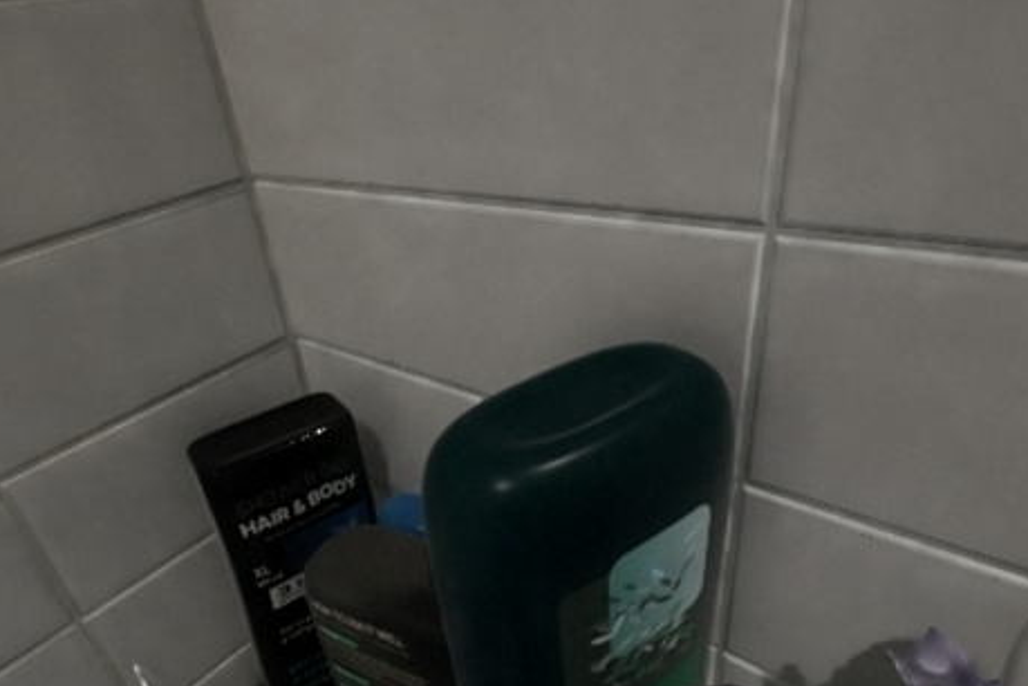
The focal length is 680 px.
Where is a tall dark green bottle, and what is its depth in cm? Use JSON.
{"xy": [619, 541], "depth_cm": 14.8}
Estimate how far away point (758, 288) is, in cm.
16.9
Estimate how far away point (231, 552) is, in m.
0.28
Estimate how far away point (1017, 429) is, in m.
0.14
